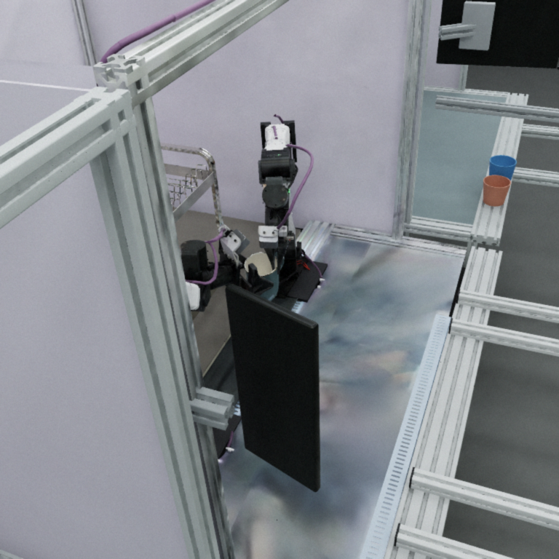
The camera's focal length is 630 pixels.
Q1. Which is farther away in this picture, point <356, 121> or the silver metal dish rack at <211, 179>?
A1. Point <356, 121>

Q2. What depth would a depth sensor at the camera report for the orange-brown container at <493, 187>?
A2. Approx. 2.03 meters

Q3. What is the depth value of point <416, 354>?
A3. Approx. 1.55 meters

